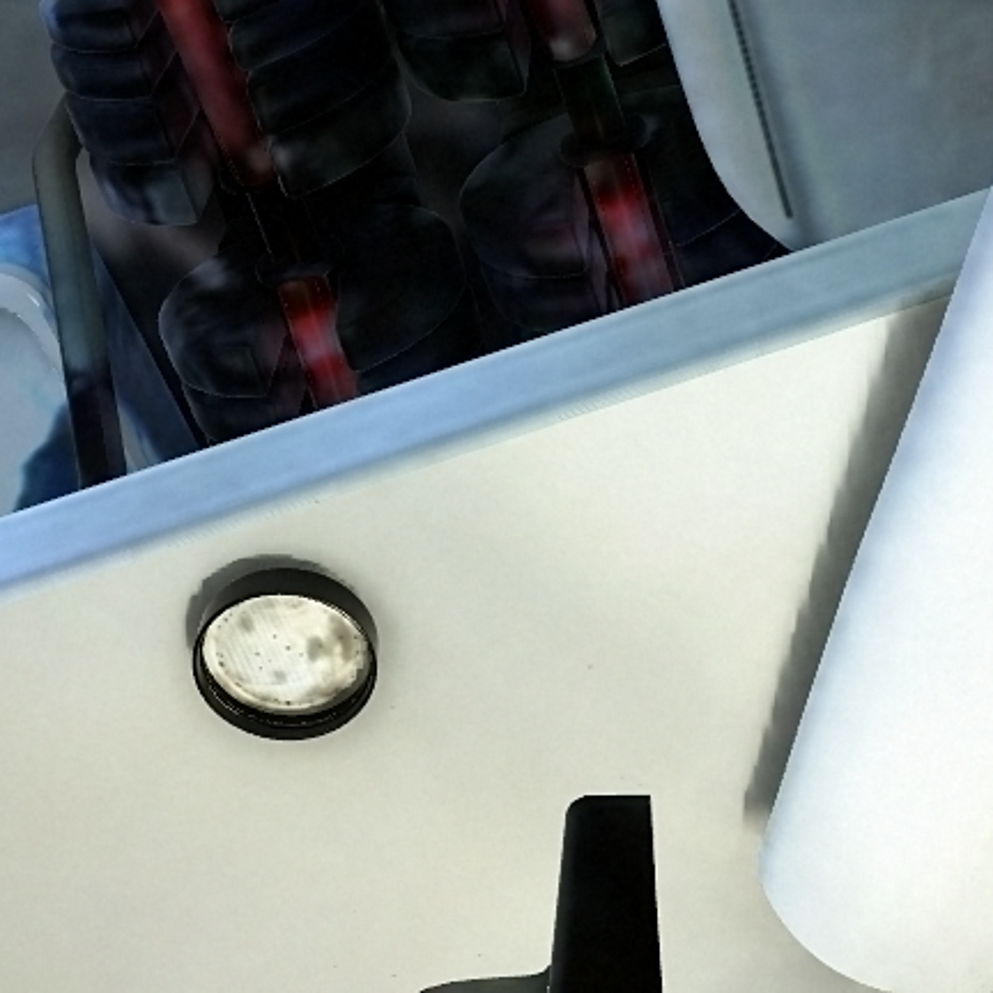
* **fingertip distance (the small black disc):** 0.399 m
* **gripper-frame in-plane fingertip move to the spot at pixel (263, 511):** Left: 0.125 m and down: 0.061 m
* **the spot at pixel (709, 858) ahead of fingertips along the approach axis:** 0.392 m
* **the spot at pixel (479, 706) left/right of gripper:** Left
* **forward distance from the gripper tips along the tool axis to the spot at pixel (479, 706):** 0.373 m
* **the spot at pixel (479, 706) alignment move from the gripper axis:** Left: 0.070 m and down: 0.125 m
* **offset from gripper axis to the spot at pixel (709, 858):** Left: 0.003 m and down: 0.182 m
